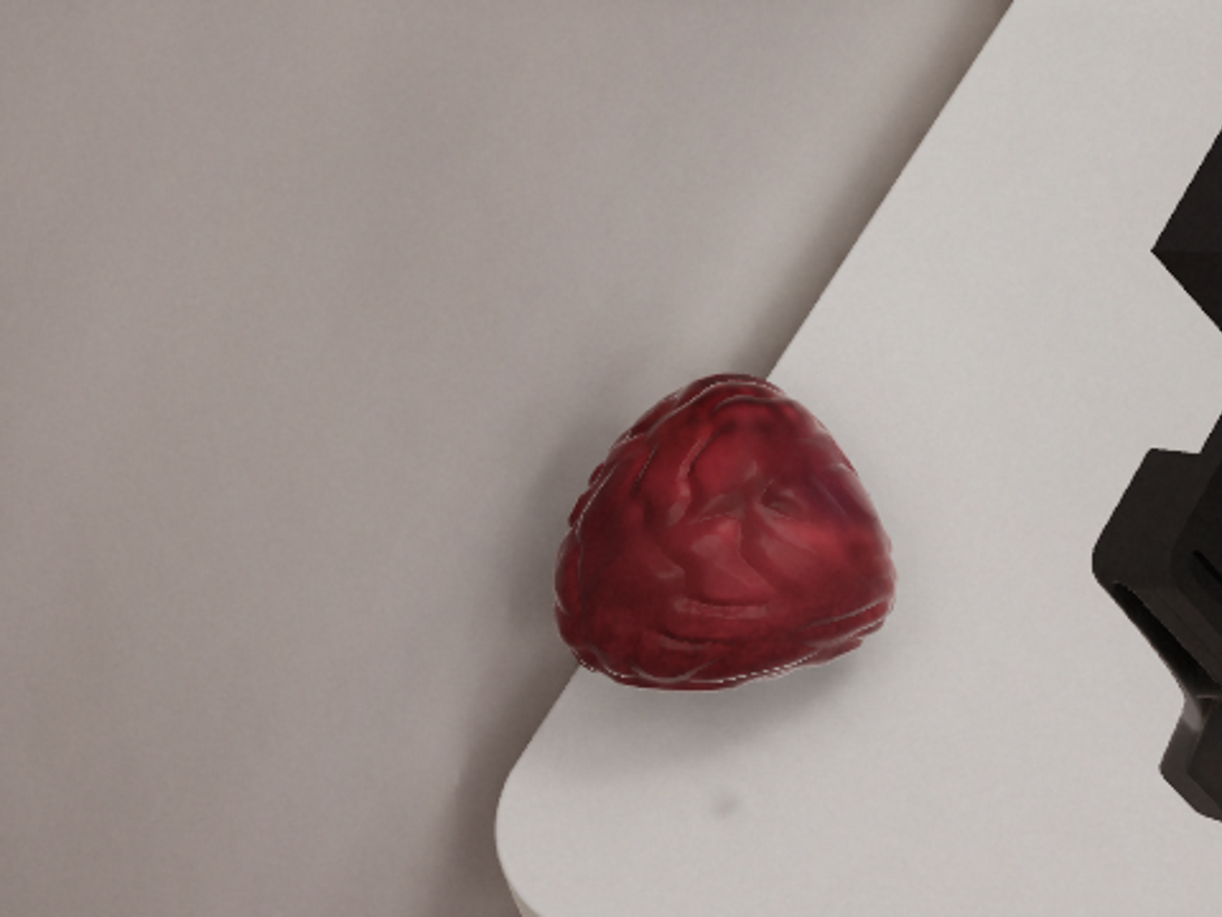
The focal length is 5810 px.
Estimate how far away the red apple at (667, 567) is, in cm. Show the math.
Physical span ≈ 7.1 cm
Endpoints: (555, 624), (857, 473)
Span in pixels = √((857 - 555)² + (624 - 473)²) = 338 px
Depth = focal length × physical span / span in pixels = 5810 × 7.1 / 338 = 122.0 cm
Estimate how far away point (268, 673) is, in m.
1.163
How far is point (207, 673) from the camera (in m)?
1.139
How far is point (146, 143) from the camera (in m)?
1.034
